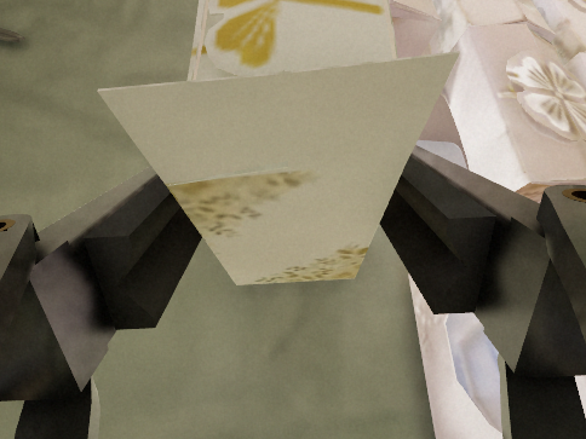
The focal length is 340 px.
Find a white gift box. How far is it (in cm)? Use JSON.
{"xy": [319, 162], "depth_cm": 6.8}
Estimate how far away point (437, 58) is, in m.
0.048
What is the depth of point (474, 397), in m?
0.166
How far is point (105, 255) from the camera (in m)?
0.056
